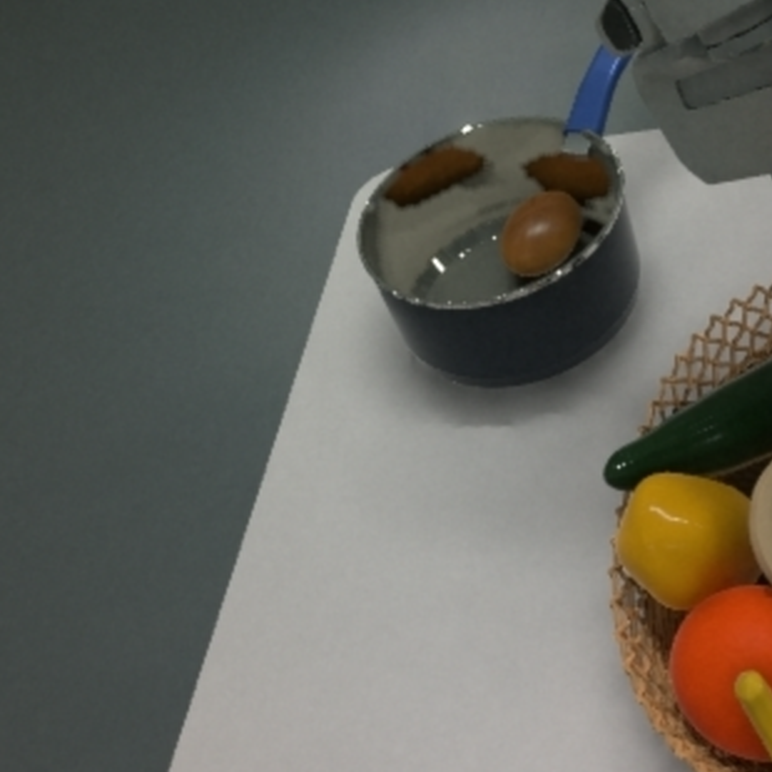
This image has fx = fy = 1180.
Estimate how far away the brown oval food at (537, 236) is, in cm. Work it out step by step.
Actual span ≈ 6.5 cm
Endpoints: (508, 266), (574, 199)
Span in the image = sqrt((574 - 508)^2 + (266 - 199)^2) = 94 px
Depth = focal length * actual span / span in the image = 1180 * 6.5 / 94 = 81.6 cm
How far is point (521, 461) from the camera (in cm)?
68.7
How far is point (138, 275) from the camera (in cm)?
222.3
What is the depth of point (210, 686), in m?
0.643
